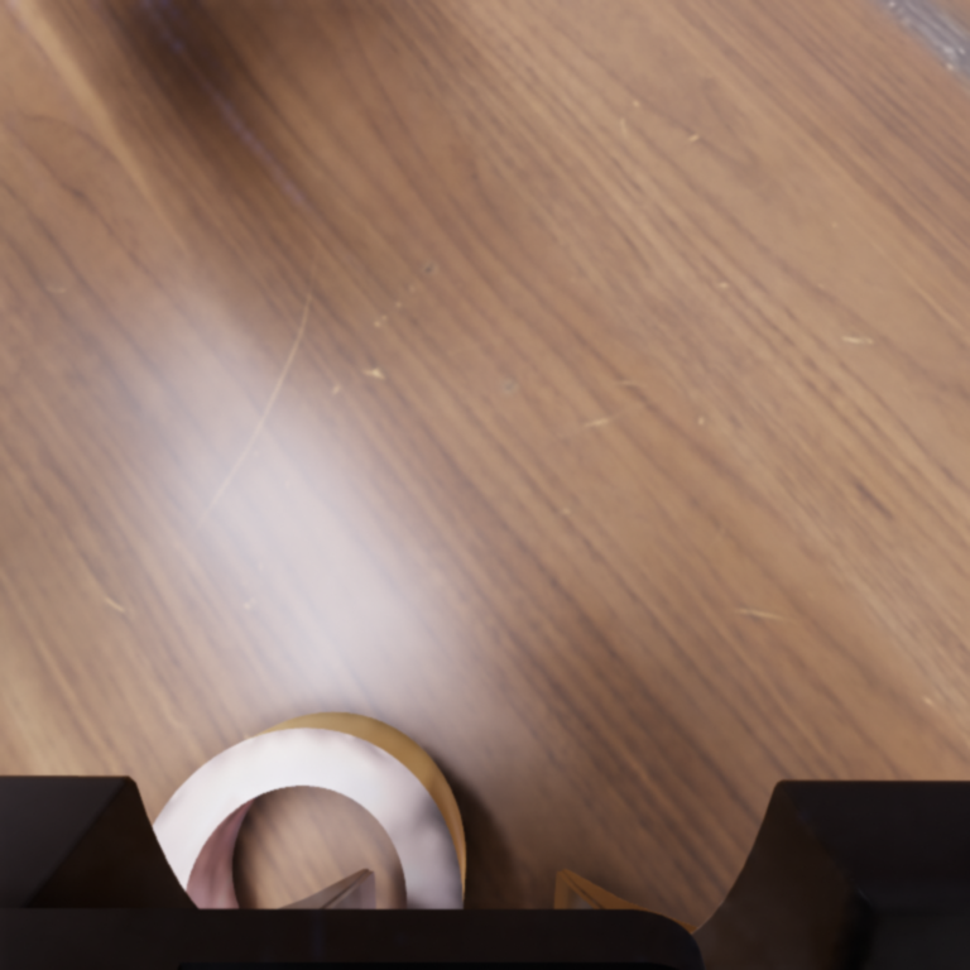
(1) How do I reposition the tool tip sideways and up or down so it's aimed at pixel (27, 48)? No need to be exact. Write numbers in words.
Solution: Fifteen centimetres left, then twenty-one centimetres up
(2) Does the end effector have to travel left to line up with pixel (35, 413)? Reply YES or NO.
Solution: YES
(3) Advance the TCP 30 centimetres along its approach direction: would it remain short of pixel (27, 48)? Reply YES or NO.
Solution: NO
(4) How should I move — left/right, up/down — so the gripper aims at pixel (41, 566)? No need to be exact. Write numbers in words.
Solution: Twelve centimetres left, then six centimetres up
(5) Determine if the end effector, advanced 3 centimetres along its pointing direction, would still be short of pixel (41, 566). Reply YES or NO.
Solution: YES
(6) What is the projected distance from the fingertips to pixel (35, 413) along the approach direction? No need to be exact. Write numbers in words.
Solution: Seven centimetres
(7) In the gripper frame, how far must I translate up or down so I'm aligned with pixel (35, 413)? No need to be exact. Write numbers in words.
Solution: Nine centimetres up
